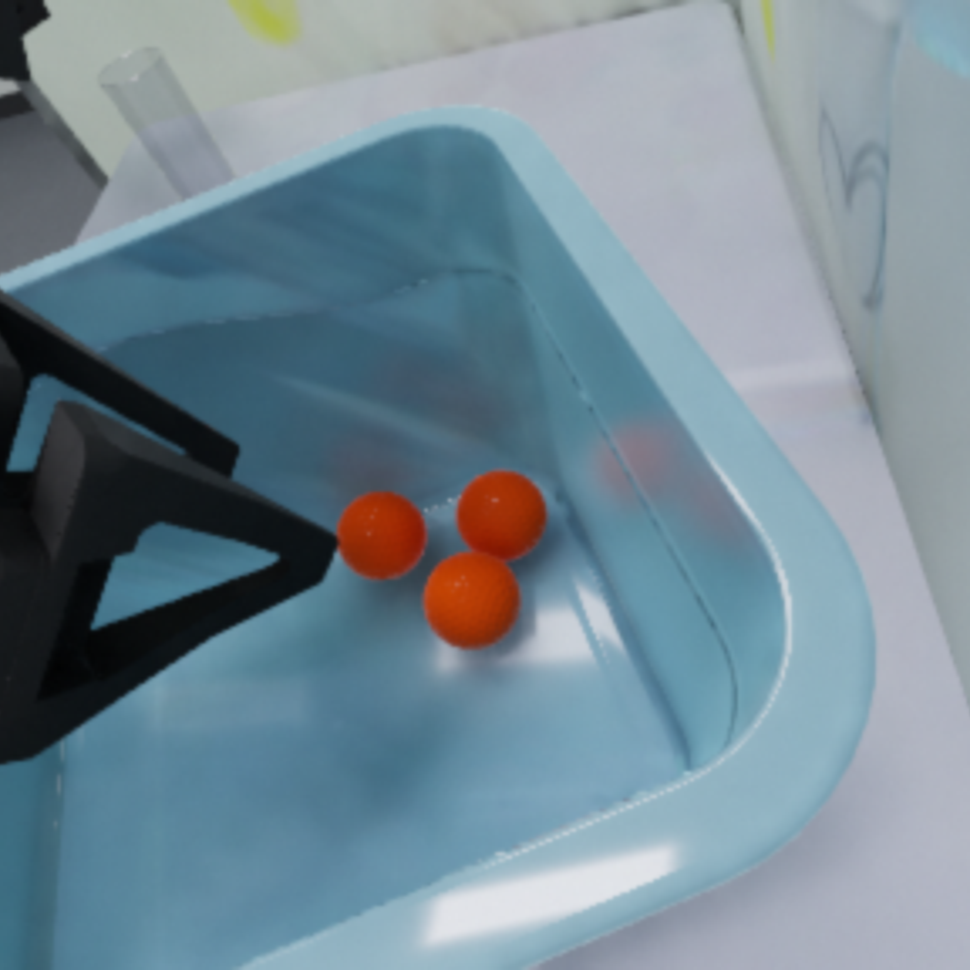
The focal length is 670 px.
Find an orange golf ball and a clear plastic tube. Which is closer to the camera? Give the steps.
Orange golf ball: at (459, 614), depth: about 27.5 cm
Clear plastic tube: at (193, 173), depth: about 47.8 cm
Comparison: 27.5 < 47.8
Closer to the camera: orange golf ball
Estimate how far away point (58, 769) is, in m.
0.32
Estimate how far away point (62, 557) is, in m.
0.11
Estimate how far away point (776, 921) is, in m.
0.23
